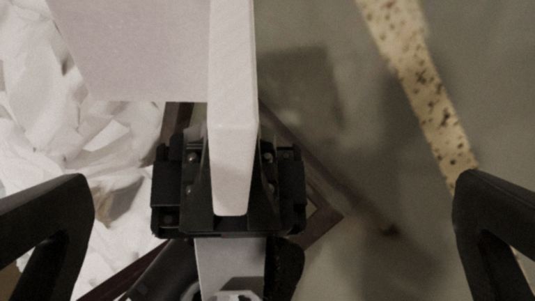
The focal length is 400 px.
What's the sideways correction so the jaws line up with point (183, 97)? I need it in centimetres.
Left by 5.1 cm

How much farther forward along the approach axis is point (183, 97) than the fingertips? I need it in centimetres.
About 13.6 cm

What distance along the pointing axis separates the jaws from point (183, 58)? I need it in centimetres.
About 12.1 cm

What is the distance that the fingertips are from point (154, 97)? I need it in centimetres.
About 15.7 cm

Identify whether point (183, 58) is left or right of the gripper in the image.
Left

